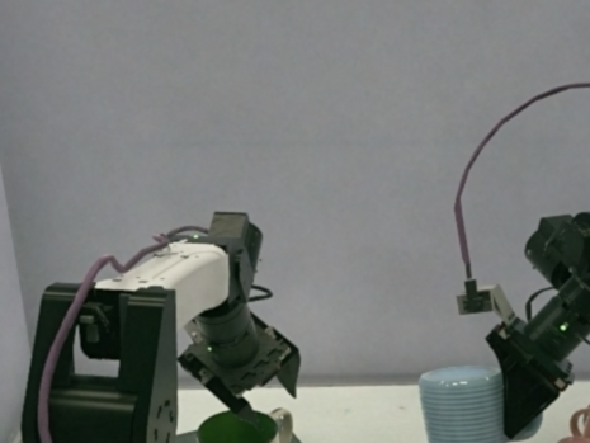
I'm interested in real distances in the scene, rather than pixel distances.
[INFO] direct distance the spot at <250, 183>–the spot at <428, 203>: 1 ft
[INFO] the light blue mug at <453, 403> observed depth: 3 ft
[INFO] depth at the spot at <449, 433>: 3 ft
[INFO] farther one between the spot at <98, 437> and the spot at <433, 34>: the spot at <433, 34>
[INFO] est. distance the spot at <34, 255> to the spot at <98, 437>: 3 ft
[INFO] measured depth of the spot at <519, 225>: 4 ft
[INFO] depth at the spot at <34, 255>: 4 ft
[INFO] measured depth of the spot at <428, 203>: 4 ft
